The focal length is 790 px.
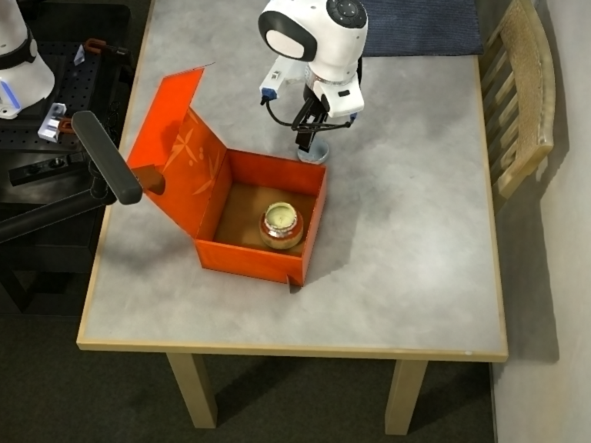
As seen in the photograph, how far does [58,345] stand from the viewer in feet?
7.304

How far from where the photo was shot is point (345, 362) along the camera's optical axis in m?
2.178

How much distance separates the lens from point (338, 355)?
140.1 cm

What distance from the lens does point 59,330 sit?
88.67 inches

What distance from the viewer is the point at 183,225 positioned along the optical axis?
137.4 cm

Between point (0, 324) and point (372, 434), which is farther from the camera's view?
point (0, 324)

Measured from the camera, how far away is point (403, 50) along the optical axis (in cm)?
177.3

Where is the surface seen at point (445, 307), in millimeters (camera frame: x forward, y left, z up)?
(1425, -272, -155)

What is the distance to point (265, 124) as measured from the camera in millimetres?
1667

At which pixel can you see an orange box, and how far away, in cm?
(196, 191), 141.5 cm

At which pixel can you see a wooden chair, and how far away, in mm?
[535,123], 1502 mm

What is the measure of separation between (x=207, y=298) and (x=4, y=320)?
1.071 meters

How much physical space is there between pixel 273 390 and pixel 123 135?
33.44 inches

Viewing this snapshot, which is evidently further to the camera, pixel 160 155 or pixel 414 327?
pixel 414 327

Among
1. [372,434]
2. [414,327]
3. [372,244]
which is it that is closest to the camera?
[414,327]

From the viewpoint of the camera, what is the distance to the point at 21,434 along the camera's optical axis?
6.857ft

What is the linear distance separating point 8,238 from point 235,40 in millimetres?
842

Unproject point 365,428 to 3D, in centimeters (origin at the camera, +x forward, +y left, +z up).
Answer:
(207.6, -18.5, -54.2)

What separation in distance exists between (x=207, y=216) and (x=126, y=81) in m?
0.530
